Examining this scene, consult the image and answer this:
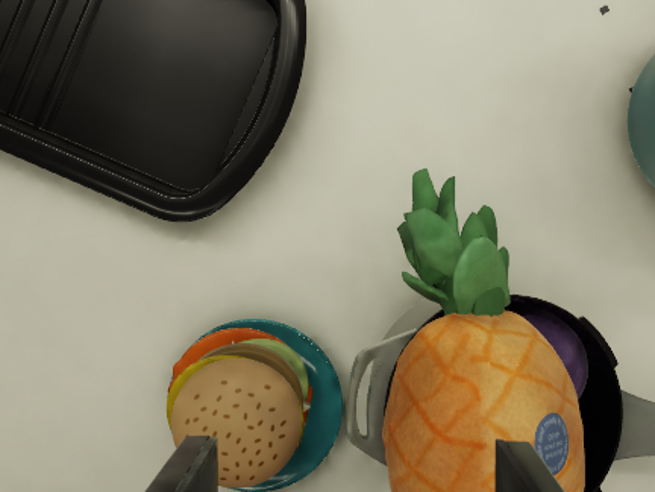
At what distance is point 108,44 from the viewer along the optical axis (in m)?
0.413

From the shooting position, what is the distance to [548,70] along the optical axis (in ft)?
1.329

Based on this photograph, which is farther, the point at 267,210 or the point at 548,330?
the point at 267,210

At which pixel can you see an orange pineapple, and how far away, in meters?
(451, 395), 0.273 meters

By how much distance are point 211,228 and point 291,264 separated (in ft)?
0.167

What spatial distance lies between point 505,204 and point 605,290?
0.253 feet

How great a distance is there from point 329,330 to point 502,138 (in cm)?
14.9

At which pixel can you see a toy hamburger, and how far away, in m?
(258, 436), 0.358 m

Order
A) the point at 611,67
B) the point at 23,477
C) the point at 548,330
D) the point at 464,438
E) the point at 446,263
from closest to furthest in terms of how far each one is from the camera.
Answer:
the point at 464,438
the point at 446,263
the point at 548,330
the point at 611,67
the point at 23,477

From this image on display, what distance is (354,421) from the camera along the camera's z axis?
331 mm

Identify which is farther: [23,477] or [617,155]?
[23,477]

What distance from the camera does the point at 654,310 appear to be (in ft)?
1.349

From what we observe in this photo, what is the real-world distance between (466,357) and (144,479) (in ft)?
0.788

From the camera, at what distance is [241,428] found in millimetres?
356

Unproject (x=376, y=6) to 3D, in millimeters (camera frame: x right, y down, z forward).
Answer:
(28, -137, 407)

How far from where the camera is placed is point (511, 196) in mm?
411

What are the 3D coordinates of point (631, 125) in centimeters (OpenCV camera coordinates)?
(16.9, -6.7, 39.1)

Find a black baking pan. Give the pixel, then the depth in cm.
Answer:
[188,64], 41.2 cm

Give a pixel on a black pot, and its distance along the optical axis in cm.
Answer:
(604, 425), 35.0 cm

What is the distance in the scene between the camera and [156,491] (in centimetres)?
13.9

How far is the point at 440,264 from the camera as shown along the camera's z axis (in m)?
0.315
